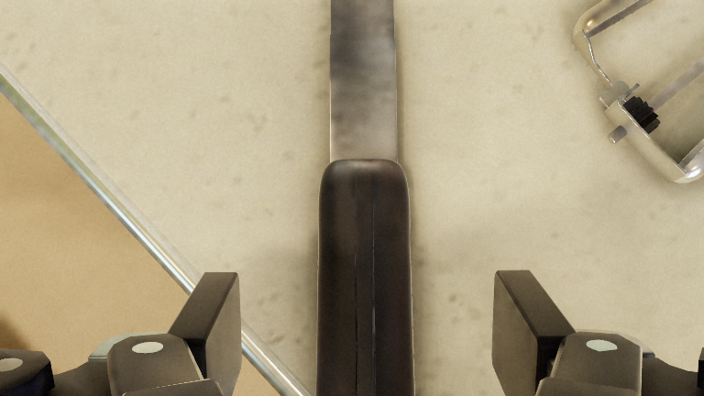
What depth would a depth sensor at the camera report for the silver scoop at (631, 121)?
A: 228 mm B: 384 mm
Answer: A
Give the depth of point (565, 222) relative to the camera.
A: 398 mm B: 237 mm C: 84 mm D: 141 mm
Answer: B
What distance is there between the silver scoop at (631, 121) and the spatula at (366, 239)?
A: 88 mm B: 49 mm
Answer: A
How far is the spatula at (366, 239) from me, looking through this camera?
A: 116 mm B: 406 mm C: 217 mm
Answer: C
